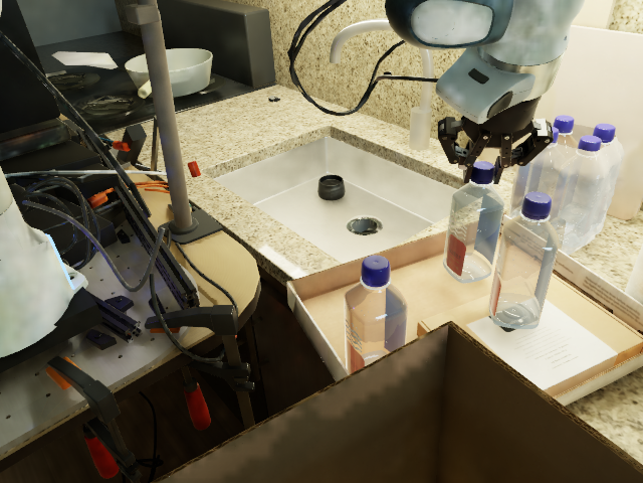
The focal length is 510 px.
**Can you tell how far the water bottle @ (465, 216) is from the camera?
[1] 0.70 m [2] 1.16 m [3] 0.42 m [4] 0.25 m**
1

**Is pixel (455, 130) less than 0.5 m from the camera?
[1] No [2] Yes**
1

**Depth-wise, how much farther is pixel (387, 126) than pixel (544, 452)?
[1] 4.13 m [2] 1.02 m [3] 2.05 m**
2

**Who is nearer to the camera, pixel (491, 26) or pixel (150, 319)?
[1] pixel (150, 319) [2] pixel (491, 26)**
2

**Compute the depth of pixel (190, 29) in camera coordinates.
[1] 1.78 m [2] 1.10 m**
1

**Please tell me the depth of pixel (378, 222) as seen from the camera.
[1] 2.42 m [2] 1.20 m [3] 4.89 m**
2

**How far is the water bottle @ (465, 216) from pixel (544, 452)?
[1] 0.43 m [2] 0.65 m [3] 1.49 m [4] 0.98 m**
1

